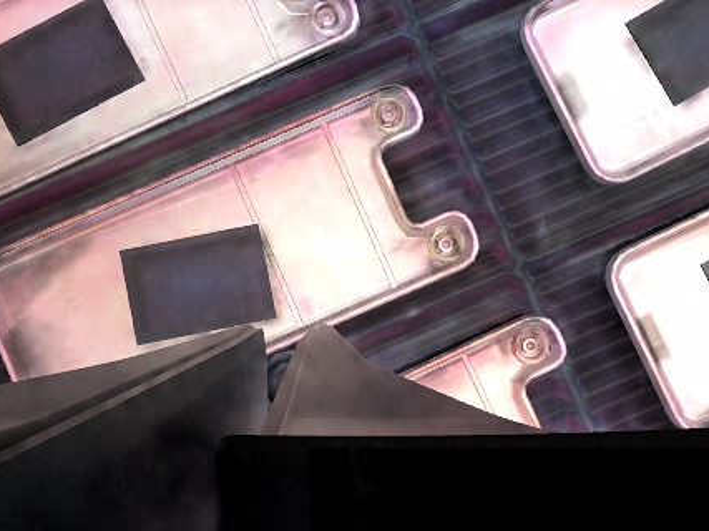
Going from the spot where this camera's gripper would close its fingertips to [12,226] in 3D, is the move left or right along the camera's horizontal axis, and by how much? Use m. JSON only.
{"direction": "left", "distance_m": 0.067}

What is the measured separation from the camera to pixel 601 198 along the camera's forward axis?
6.78 inches

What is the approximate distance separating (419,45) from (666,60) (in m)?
0.054

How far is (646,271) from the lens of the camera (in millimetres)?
168

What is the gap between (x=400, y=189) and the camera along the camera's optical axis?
0.172 m

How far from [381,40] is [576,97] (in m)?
0.045

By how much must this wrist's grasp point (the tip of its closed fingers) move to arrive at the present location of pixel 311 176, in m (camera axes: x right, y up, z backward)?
(0.000, 0.031, -0.067)

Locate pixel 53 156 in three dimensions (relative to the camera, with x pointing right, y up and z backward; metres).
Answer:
(-0.066, 0.024, -0.170)

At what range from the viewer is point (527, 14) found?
0.548 feet

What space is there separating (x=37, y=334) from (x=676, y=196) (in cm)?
14.2

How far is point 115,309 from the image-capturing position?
0.555 feet

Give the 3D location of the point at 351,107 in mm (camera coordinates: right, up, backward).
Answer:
(-1, 34, -168)

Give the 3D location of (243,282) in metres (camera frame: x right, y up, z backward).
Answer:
(-0.024, -0.004, -0.168)

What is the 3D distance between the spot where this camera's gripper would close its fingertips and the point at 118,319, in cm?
7.9

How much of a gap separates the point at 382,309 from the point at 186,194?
5.0 centimetres

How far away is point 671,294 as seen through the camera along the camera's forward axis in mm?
168

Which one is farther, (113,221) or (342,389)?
(113,221)

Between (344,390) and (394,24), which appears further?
(394,24)

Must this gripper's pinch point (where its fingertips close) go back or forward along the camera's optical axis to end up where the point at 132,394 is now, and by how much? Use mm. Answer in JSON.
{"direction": "back", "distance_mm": 53}

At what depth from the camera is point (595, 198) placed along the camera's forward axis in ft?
0.563

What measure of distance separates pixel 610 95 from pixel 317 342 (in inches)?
4.73

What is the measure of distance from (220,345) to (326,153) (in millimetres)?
99

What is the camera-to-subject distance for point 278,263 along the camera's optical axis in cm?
16.9

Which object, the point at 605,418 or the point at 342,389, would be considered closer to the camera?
the point at 342,389

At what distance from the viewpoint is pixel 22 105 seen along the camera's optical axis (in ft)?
0.558
